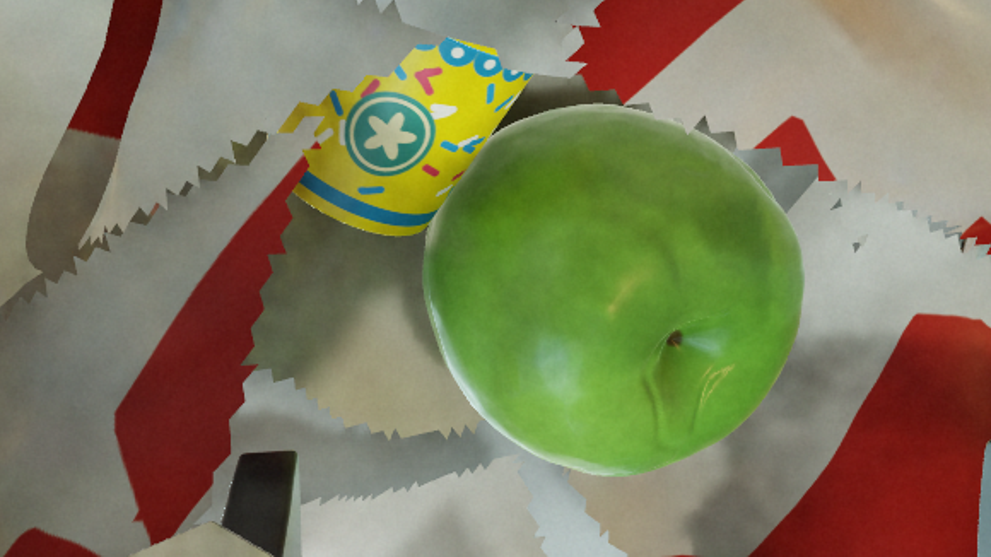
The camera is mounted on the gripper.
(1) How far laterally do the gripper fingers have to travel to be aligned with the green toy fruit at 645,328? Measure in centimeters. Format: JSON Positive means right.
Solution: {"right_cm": 1.8}
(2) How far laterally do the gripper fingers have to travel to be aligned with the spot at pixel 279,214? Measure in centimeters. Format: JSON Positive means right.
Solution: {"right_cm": -4.7}
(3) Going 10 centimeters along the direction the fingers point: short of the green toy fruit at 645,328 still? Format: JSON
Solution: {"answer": false}
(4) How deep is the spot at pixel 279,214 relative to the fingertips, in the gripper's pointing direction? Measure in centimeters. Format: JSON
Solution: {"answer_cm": 3.3}
